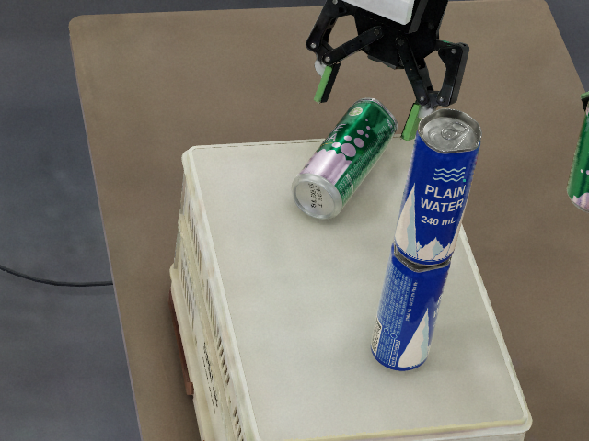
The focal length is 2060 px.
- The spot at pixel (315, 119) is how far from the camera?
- 2.35 m.
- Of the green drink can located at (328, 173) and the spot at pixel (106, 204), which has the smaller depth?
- The green drink can located at (328, 173).
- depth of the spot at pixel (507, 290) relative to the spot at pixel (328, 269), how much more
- 0.30 m.
